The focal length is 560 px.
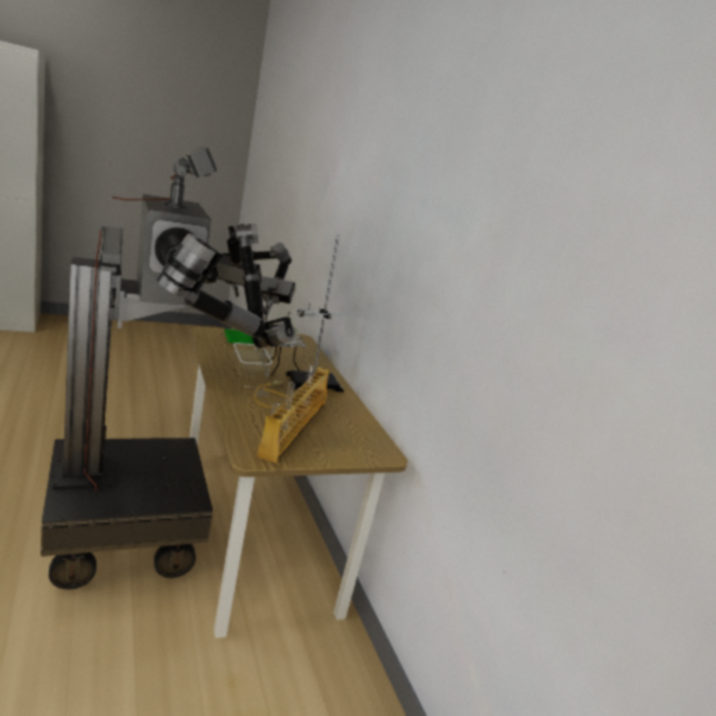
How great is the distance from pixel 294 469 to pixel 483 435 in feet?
1.871

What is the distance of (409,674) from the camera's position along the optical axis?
72.74 inches

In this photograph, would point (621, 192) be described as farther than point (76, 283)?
No

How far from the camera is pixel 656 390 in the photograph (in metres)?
1.086

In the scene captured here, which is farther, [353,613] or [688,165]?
[353,613]

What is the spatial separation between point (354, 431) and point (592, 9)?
1.395 metres

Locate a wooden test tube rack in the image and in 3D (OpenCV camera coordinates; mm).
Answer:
[276, 441], at (-245, 249, 1667)

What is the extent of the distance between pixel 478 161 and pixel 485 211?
0.544ft

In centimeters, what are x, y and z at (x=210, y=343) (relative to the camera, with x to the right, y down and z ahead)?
(-65.3, -6.5, 246.5)

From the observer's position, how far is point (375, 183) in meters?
2.273

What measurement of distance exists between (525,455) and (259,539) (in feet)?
4.827

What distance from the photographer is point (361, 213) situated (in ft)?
7.815

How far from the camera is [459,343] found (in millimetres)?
1687

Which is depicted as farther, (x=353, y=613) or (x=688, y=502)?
(x=353, y=613)

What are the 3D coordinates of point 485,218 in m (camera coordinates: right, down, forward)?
(0.368, -0.400, 1.601)

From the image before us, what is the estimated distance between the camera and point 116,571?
2.127 m

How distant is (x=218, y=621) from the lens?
6.298 feet

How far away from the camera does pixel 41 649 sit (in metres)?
1.773
